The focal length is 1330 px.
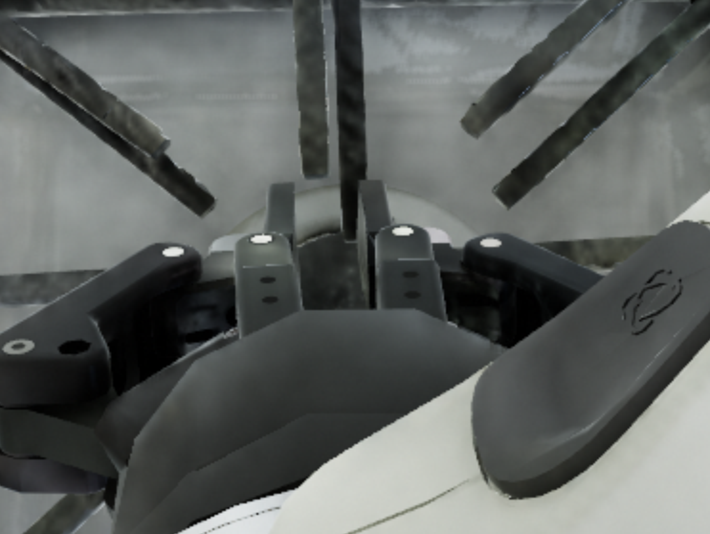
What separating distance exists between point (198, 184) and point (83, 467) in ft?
0.411

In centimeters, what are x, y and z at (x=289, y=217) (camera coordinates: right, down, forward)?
(-1.5, -1.1, 30.1)

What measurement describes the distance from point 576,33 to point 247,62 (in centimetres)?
11.5

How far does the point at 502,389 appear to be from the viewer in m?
0.130

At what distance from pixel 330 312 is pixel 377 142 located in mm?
218

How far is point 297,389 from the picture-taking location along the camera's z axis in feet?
0.574

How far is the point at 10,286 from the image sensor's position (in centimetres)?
32.4

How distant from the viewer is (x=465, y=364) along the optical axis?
18.6cm

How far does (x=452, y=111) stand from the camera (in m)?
0.409

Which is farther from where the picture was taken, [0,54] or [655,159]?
[655,159]

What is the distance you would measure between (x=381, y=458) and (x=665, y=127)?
293 millimetres

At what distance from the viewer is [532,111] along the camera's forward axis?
410mm

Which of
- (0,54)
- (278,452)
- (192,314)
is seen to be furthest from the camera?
(0,54)

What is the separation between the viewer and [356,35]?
352 millimetres

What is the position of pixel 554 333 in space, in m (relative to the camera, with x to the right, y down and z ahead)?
(0.020, 0.007, 0.133)

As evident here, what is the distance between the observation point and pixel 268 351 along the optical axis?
0.619 ft

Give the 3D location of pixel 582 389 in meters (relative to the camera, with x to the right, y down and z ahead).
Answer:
(0.021, 0.011, 0.124)

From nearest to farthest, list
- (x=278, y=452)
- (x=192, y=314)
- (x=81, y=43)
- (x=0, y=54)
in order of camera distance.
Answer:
(x=278, y=452), (x=192, y=314), (x=0, y=54), (x=81, y=43)

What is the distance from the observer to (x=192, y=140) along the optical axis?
1.333ft

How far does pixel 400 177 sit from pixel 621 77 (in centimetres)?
8.2

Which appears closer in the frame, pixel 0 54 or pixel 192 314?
pixel 192 314

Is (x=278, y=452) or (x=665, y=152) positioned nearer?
(x=278, y=452)

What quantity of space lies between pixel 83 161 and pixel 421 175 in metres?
0.103
